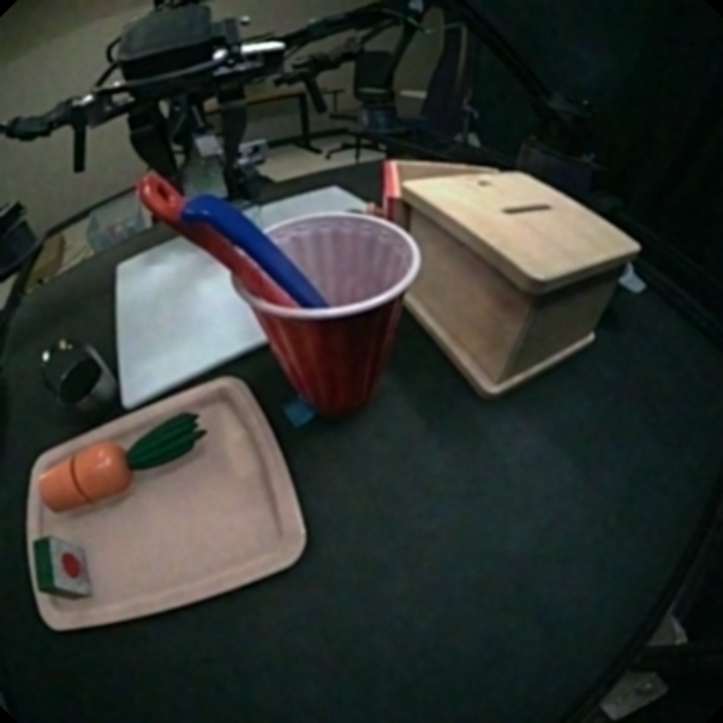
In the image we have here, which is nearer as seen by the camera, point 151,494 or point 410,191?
point 151,494

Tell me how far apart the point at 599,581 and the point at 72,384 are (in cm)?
44.8

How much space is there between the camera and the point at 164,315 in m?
0.309

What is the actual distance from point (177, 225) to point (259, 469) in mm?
159

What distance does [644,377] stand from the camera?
25.7 centimetres

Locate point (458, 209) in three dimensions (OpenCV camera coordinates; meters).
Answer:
(0.066, -0.104, 0.213)

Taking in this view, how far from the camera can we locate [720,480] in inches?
6.79

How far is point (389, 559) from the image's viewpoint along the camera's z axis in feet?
0.582

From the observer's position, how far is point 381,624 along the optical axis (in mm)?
152

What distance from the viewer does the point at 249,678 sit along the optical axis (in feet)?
0.416

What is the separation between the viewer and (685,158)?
318mm

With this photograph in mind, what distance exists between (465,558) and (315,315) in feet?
0.532

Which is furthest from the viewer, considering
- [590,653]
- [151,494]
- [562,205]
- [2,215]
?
[2,215]

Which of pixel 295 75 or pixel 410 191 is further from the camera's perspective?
pixel 295 75

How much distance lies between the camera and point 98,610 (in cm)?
12.8

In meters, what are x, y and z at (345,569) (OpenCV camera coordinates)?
(-0.009, 0.120, 0.174)

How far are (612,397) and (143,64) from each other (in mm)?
390

